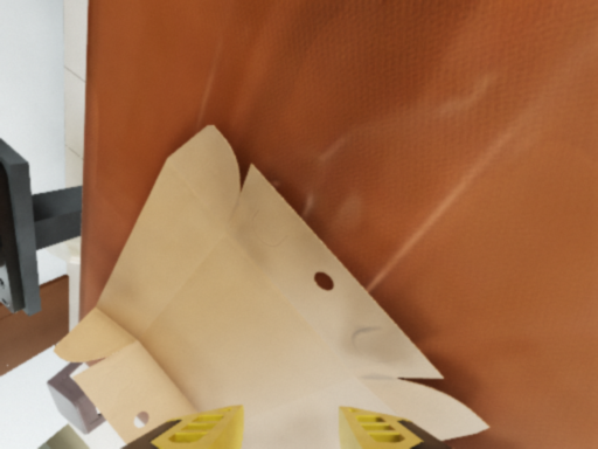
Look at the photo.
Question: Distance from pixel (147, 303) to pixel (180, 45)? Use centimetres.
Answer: Close to 18.5 centimetres.

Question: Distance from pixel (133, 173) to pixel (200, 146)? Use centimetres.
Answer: Close to 7.7 centimetres.

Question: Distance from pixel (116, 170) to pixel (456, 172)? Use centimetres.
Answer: Close to 20.2 centimetres.

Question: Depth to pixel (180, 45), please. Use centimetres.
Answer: Estimated at 13.0 centimetres.

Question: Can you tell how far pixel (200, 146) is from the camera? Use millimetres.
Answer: I'd say 130 millimetres.

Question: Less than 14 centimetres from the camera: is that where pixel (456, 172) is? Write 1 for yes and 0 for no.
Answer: 1

